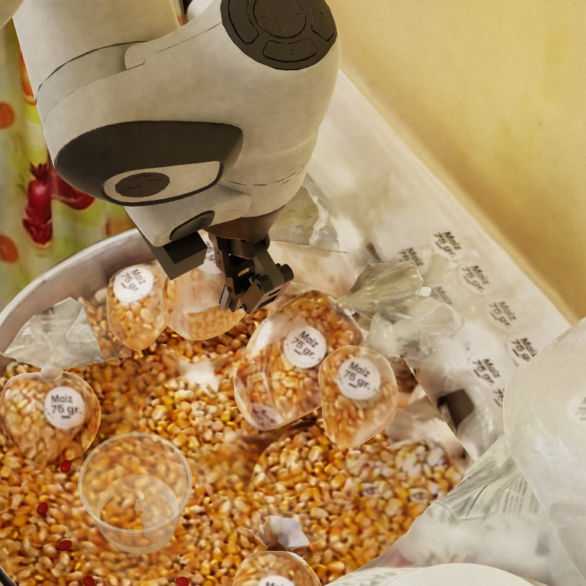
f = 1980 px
> I'm wondering how far the filled kernel bag located at (59, 407) is from the clear plastic cup located at (165, 491). [m] Just the number.
0.10
> Between the point at (172, 28) and the point at (426, 513), how far is it (m)? Just the number.
0.35
> How far is the filled kernel bag located at (59, 407) from where the picture was taken (m)? Just the number.
1.39
> camera to the point at (147, 416) longer than camera to the point at (268, 123)?
yep
> which one closer to camera, the point at (361, 468) or the point at (172, 28)?
point at (172, 28)
> Please give distance of the point at (147, 416) from the point at (361, 468). [m] Just the number.
0.16
> What depth would a depth sensor at the camera report for the clear plastic cup located at (165, 491) (m)? Just the number.
1.40
> Distance of the point at (551, 561) from camera < 2.4m?
yep
